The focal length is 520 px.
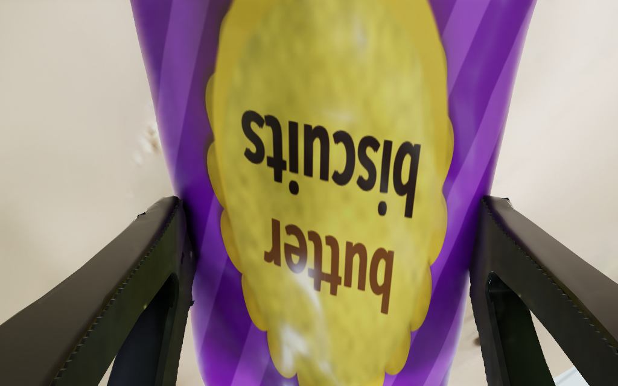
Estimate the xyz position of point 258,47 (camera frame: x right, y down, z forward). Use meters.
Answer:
(-0.008, -0.022, 0.080)

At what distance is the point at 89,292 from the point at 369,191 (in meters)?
0.046

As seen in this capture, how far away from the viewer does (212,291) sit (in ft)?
0.325

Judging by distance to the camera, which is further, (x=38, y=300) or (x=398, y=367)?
(x=398, y=367)

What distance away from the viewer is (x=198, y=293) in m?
0.101

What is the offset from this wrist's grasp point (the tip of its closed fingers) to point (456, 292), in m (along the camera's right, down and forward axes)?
(0.025, 0.014, 0.001)

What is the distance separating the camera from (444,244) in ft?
0.307

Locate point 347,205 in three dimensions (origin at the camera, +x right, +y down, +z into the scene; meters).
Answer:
(0.007, 0.002, 0.087)

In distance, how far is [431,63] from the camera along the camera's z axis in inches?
3.26

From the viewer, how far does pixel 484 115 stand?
8.8cm

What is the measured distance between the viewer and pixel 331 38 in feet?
0.259

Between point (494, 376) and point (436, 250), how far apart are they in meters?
0.023

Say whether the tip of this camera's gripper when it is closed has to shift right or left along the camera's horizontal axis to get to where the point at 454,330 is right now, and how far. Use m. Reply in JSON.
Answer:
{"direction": "right", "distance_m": 0.025}

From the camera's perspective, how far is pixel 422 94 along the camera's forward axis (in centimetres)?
8.4

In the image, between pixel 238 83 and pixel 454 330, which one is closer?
pixel 238 83

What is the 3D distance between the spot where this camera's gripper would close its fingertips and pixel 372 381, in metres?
0.033

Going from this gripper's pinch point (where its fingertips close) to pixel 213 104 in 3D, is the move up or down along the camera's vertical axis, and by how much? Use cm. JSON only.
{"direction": "up", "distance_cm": 2.0}

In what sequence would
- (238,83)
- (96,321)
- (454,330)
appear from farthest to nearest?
(454,330)
(238,83)
(96,321)

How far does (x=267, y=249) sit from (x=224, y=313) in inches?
0.70

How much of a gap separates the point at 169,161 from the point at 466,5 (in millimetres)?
57

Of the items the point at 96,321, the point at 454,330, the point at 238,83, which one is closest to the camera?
the point at 96,321

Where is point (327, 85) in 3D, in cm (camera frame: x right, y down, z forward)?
(0.3, -1.7, 8.1)

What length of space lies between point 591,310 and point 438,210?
0.033m

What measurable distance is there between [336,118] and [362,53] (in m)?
0.011

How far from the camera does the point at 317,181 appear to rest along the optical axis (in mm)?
86

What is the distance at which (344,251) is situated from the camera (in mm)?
90
